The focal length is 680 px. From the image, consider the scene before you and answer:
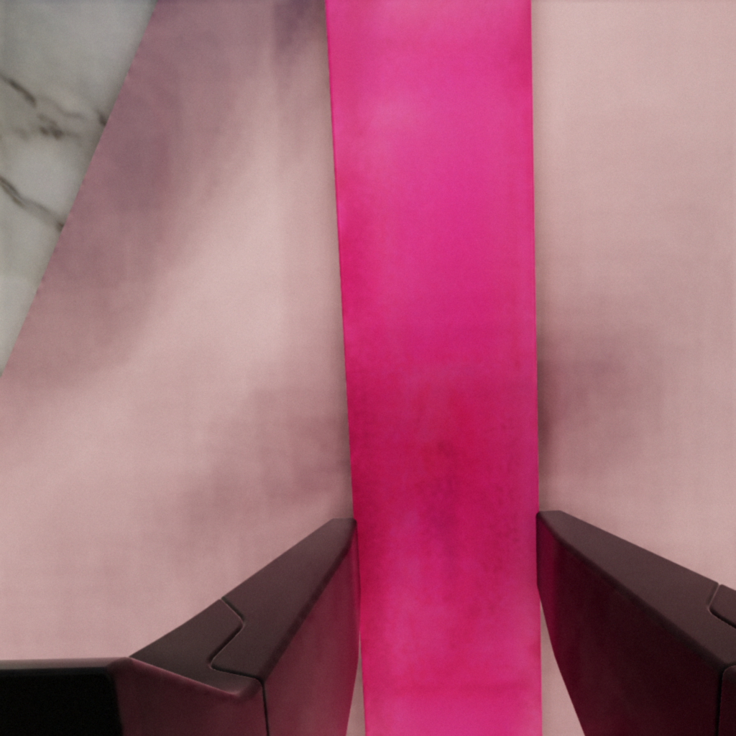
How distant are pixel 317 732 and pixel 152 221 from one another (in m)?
0.086

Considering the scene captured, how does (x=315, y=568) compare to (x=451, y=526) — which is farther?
(x=451, y=526)

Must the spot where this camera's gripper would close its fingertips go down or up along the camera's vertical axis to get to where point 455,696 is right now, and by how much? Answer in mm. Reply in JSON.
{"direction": "down", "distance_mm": 24}

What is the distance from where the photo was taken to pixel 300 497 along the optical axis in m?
0.127

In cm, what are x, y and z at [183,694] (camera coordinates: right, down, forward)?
(-1.1, 2.0, 4.1)

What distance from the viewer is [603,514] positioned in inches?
4.95

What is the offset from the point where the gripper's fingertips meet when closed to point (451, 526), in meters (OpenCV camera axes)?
(0.002, -0.004, -0.004)

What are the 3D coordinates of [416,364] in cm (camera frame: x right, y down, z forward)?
(0.7, -0.1, 10.0)

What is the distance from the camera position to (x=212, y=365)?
0.123 metres

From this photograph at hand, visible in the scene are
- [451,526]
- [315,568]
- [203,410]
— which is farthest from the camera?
[203,410]

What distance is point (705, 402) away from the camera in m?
0.121

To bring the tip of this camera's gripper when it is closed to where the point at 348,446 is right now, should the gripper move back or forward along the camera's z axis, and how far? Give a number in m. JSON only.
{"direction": "forward", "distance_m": 0.018}

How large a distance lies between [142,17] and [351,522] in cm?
9.1

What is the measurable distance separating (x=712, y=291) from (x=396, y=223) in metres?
0.060

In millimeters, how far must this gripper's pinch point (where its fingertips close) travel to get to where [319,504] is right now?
28

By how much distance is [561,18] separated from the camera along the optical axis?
11.0 cm

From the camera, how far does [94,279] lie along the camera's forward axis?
121 mm

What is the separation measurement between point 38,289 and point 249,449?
4.7cm

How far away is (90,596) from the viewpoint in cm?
13.2

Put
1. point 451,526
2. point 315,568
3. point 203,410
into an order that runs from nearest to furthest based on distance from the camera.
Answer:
point 315,568, point 451,526, point 203,410

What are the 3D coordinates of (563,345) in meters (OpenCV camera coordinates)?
(0.035, -0.004, 0.120)

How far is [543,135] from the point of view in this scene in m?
0.114

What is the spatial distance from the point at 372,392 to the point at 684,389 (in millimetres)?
60

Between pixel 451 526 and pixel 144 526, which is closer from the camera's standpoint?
pixel 451 526

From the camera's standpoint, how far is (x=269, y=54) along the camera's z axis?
113mm

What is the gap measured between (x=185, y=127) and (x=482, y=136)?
0.171 feet

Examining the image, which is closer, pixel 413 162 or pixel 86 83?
pixel 413 162
